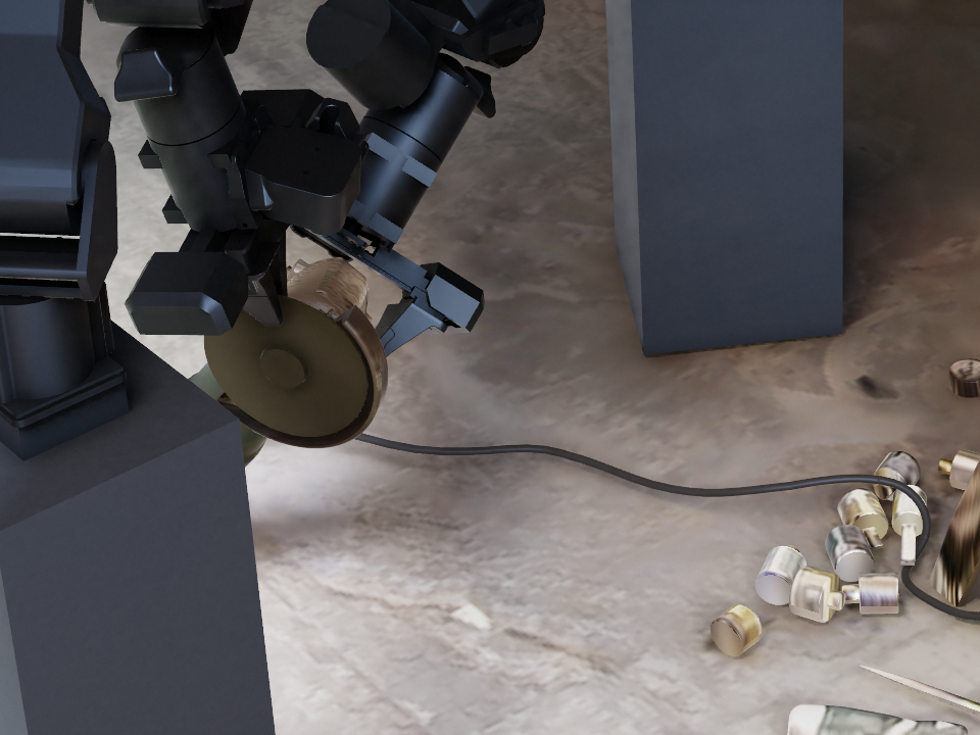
How far is the black power cord seen at (x=364, y=437) to the metal cylinder seen at (x=813, y=600)? (Unit: feet)

1.1 ft

Before I do anything, I need to know how wide the metal cylinder seen at (x=813, y=600) is. (Unit: feet)

0.1 ft

How far does the camera sit from the black power cord seen at (x=364, y=437)? (Unit: feet)

7.9 ft

